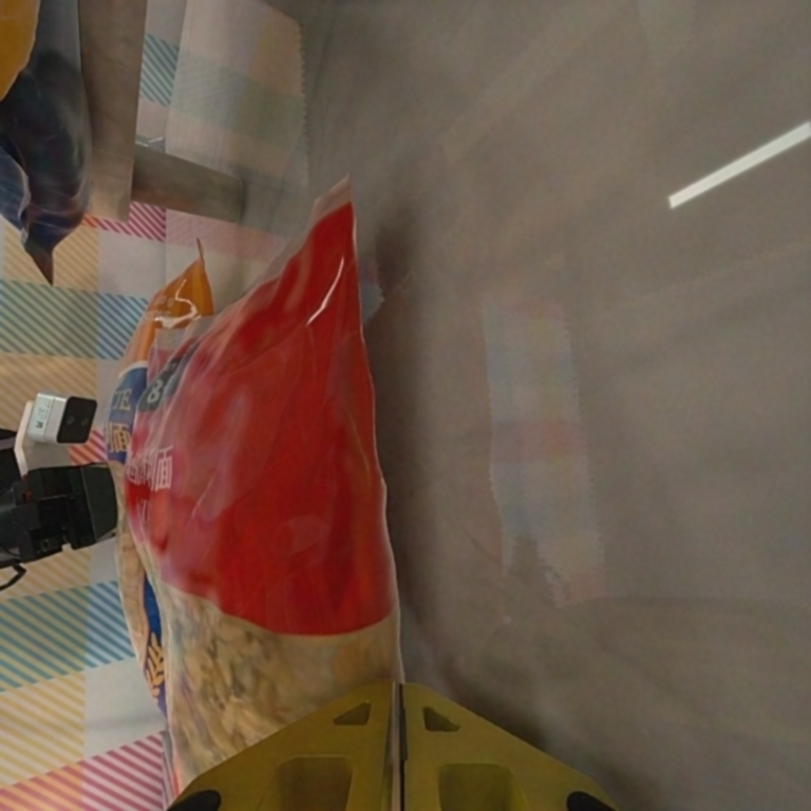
Q1. Up or down from the gripper's aim in the wrist cam: how far to the grey shelf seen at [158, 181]? Answer in inches. Just the number. Count up as positive.
A1. 5.0

Q2. For alignment with the grey shelf, what lateral step should the arm take? Answer in inches. Just the number. Use signs: + is right.
A2. -4.5

Q3. Checking: how far is the grey shelf from my camera right now? Answer in inches. Just the number.
A3. 7.9

